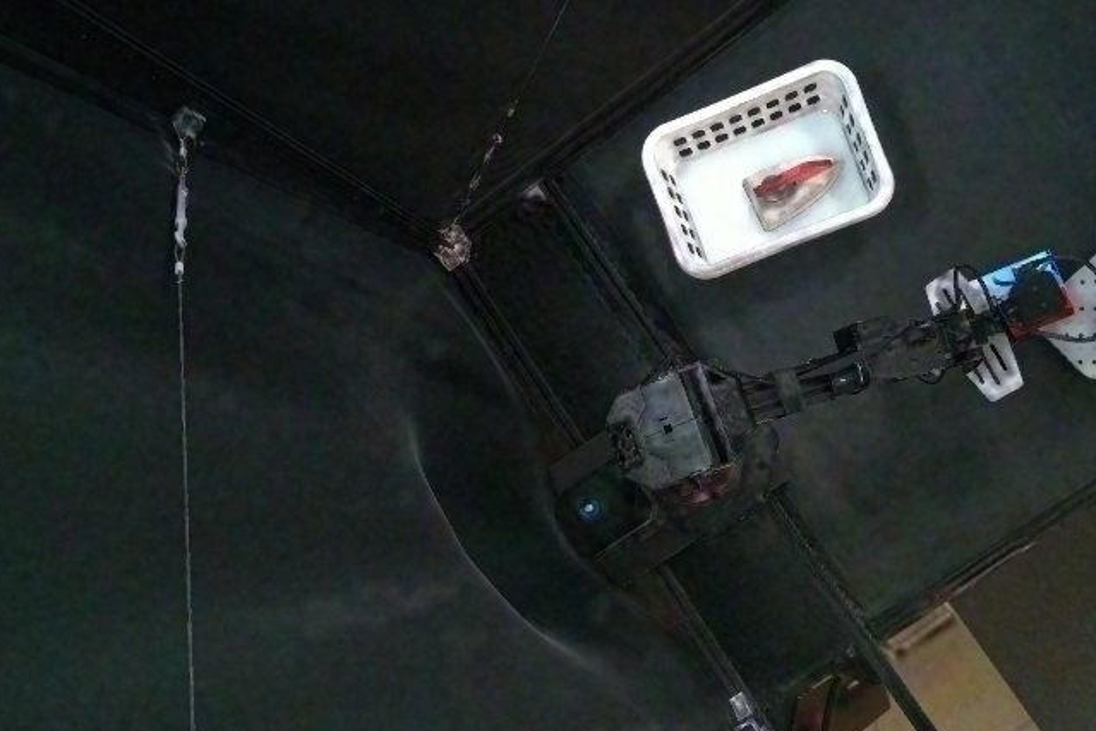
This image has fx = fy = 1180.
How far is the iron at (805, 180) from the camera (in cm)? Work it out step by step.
Real size ≈ 12.8 cm
Edges: (753, 207), (844, 161)
Size in pixels = √((844 - 753)² + (207 - 161)²) = 102 px
Depth = focal length × real size / size in pixels = 1180 × 12.8 / 102 = 148.1 cm
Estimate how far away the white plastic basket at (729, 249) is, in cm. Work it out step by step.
Real size ≈ 27.5 cm
Edges: (658, 210), (873, 127)
Size in pixels = √((873 - 658)² + (210 - 127)²) = 230 px
Depth = focal length × real size / size in pixels = 1180 × 27.5 / 230 = 141.1 cm
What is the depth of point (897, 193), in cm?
150.0
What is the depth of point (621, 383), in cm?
156.2
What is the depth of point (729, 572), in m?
1.520
